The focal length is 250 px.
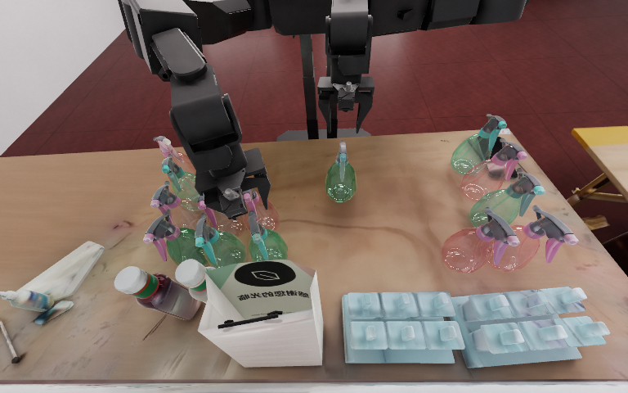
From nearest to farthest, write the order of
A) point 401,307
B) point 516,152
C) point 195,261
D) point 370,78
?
point 195,261, point 401,307, point 370,78, point 516,152

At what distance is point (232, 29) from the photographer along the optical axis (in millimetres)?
625

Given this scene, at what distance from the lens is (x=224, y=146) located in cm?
32.4

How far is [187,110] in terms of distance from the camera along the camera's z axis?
11.60 inches

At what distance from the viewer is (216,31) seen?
1.950 feet

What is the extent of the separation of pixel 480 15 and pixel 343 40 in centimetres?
25.0

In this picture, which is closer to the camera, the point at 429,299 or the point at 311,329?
the point at 311,329

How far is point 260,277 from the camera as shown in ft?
1.320

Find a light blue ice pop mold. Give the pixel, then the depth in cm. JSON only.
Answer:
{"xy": [523, 313], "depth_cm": 43.9}

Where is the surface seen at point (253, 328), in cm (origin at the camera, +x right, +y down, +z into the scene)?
(-8.2, 18.0, 34.0)

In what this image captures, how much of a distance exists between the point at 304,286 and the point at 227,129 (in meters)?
0.270

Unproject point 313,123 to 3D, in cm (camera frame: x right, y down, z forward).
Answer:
(-0.2, -34.4, 117.4)

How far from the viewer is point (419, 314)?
17.65 inches

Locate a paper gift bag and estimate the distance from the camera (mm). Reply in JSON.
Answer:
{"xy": [262, 297], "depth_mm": 451}

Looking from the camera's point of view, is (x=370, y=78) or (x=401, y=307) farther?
(x=370, y=78)

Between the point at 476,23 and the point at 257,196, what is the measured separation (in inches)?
20.75

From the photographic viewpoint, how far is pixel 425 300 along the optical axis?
0.461 meters

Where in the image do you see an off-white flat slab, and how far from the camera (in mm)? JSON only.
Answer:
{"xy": [76, 264], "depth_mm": 630}

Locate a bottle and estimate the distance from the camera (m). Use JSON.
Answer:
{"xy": [164, 291], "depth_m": 0.446}

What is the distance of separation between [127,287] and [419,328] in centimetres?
48.2

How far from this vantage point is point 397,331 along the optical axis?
43.6 cm
